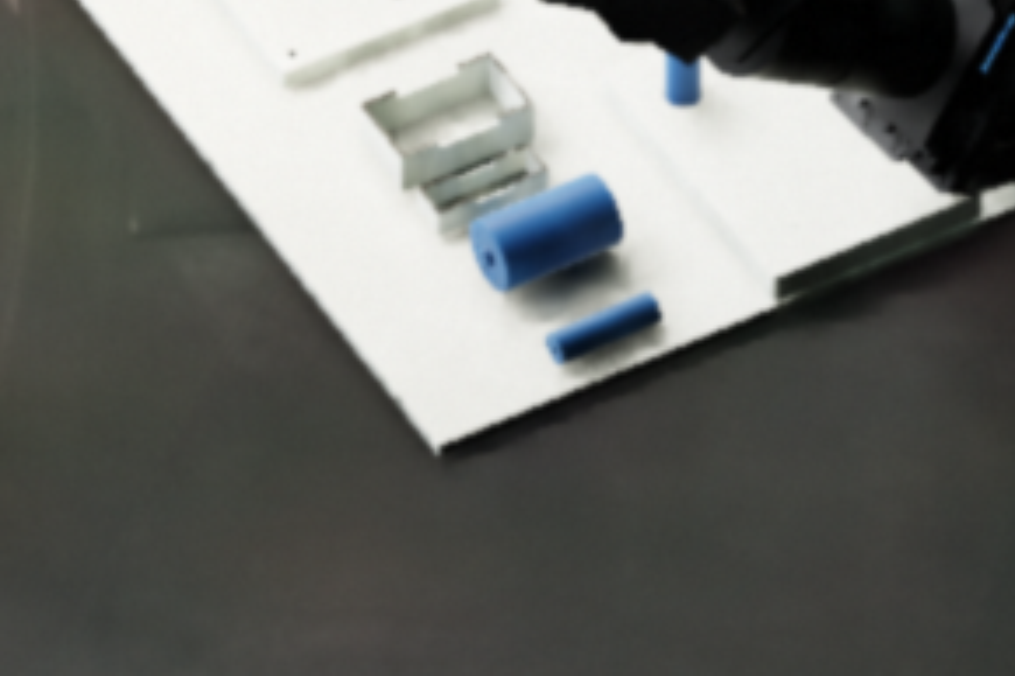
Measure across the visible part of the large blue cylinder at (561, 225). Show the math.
Actual size ≈ 6.5 cm
Edges: (476, 261), (615, 203)
Apparent size = sqrt((615 - 476)^2 + (261 - 203)^2) = 151 px
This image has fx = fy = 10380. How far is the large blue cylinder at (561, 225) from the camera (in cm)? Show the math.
Depth = focal length * actual size / apparent size = 10380 * 6.5 / 151 = 446.8 cm
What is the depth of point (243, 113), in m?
4.548
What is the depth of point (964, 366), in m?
4.440
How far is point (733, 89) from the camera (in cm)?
453.9
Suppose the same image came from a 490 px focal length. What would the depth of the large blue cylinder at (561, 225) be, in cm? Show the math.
Depth = focal length * actual size / apparent size = 490 * 6.5 / 151 = 21.1 cm
